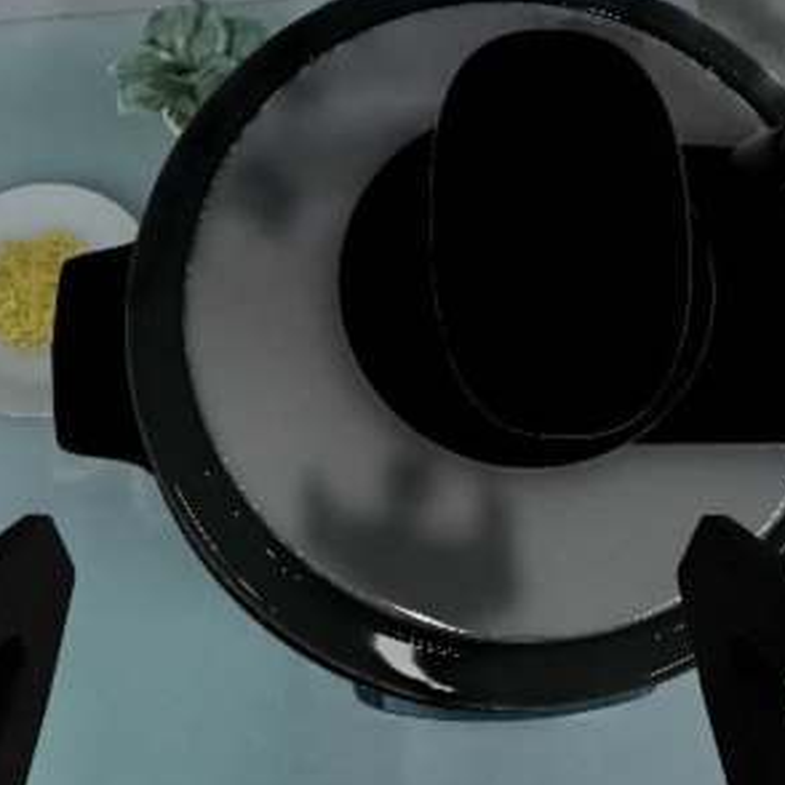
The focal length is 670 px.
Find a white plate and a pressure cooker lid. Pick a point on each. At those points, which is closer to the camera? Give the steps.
White plate: pixel (57, 209), depth ≈ 44.1 cm
Pressure cooker lid: pixel (377, 401), depth ≈ 18.9 cm
Compare the depths: 18.9 < 44.1
Answer: pressure cooker lid
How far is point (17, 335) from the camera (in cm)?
42.8
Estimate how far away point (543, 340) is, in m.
0.146
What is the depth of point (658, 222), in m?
0.150
